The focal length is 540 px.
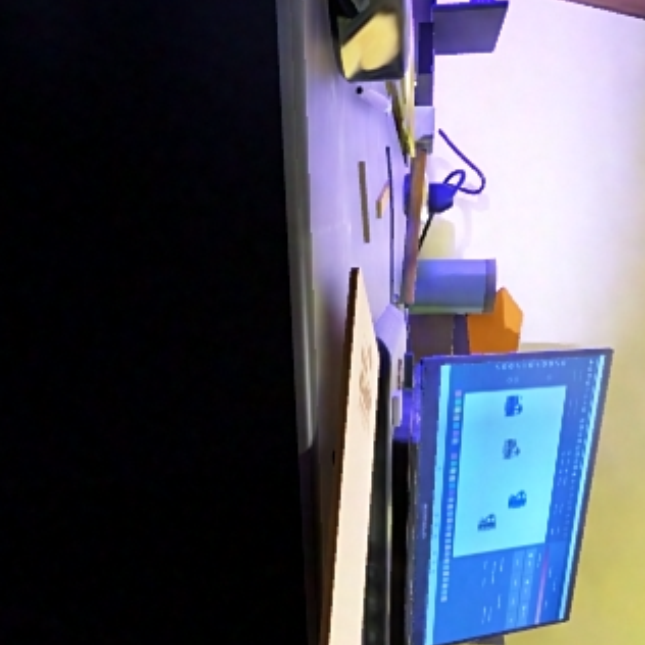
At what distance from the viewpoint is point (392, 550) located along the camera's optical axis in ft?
1.035

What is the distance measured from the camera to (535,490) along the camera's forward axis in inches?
22.65

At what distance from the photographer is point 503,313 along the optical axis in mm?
883

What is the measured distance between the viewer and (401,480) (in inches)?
12.21

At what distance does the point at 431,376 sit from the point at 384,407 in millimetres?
261

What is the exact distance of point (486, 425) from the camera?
1.808 ft

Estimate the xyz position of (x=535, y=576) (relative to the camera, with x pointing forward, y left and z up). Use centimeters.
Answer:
(59.1, -26.8, -32.1)

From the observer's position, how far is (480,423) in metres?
0.549

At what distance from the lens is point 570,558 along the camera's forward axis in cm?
59.9

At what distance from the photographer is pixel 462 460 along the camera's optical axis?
0.549 meters

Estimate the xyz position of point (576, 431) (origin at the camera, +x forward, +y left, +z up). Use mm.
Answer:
(578, -294, -134)

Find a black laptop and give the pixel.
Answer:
[533, 435]
